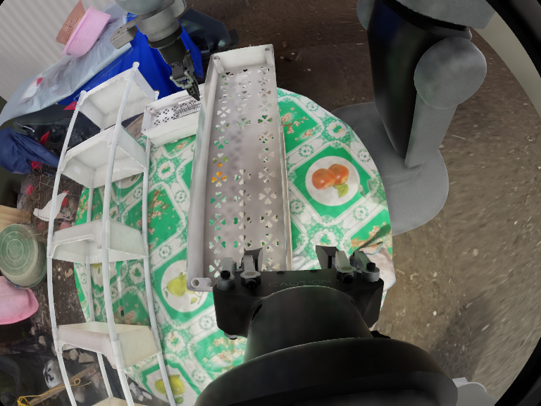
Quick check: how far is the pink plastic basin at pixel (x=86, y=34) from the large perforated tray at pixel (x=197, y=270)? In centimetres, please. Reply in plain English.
Estimated: 113.9 centimetres.
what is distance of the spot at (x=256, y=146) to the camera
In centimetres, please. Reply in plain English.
28.0 centimetres, roughly.
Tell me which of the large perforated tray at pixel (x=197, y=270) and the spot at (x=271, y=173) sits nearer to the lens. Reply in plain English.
The large perforated tray at pixel (x=197, y=270), I think.
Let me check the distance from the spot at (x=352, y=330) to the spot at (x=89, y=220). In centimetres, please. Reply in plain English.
Around 70.6 centimetres, point to point.
